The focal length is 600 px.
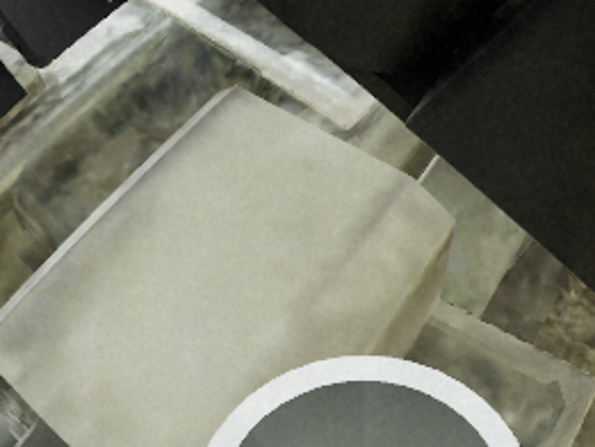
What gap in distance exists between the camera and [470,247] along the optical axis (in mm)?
407

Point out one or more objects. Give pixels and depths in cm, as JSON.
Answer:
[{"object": "tube", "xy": [288, 434], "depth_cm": 9.3}]

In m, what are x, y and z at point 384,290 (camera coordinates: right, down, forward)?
(0.027, 0.021, 0.185)

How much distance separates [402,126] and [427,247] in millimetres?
197

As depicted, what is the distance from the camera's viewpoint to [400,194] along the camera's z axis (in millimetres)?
194

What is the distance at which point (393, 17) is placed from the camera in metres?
0.10

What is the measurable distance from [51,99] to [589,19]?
0.44 metres

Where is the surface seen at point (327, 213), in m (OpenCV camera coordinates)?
(0.010, -0.003, 0.192)

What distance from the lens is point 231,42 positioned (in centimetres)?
42.6

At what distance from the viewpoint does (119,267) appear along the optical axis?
0.19 m

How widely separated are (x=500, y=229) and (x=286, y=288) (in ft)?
0.93

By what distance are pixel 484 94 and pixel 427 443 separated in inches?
2.47

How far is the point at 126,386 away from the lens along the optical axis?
16.5 cm

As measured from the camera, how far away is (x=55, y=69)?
460 mm

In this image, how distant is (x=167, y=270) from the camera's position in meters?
0.18

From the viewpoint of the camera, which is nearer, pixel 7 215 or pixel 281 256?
pixel 281 256
